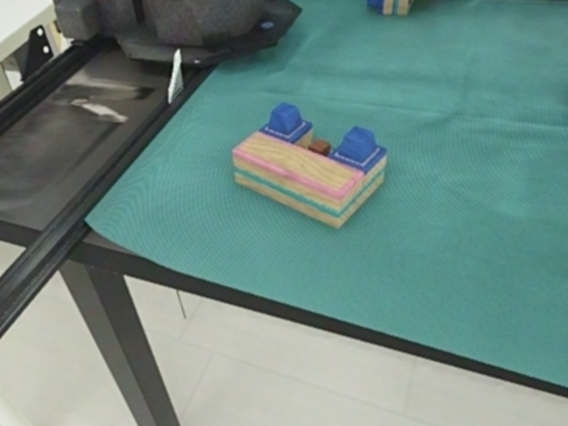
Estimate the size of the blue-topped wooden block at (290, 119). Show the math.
Real span ≈ 2.8 cm
Edges: (282, 141), (295, 106)
Span in pixels = √((295 − 282)² + (141 − 106)²) = 37 px
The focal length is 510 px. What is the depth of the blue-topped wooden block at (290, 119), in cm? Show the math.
Depth = focal length × real span / span in pixels = 510 × 2.8 / 37 = 38.6 cm
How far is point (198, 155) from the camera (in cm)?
44.7
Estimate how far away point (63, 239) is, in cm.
36.6
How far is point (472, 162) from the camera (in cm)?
39.4
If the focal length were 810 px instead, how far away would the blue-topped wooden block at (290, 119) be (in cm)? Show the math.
Depth = focal length × real span / span in pixels = 810 × 2.8 / 37 = 61.3 cm
